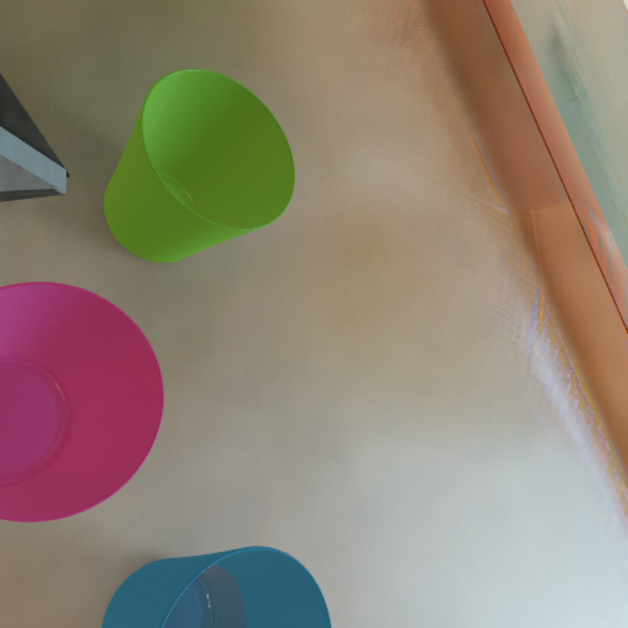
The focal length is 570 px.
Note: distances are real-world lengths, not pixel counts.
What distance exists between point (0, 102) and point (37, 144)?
1.3cm

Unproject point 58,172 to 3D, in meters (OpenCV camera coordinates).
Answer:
(-0.062, -0.034, 0.137)

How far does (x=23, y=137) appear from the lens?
12.6 cm

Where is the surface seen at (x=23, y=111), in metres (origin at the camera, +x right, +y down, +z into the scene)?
(-0.065, -0.045, 0.127)

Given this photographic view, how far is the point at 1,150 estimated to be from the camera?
4.62 inches

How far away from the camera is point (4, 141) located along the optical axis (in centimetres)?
11.8

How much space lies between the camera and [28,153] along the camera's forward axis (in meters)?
0.13

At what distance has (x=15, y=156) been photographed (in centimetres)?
12.2

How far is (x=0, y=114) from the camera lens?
0.12 metres

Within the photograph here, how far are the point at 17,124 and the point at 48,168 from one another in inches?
0.47

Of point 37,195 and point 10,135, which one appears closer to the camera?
point 10,135

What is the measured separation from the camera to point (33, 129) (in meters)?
0.13

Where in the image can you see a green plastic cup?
[171, 180]

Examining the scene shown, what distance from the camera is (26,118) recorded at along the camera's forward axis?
0.418 ft
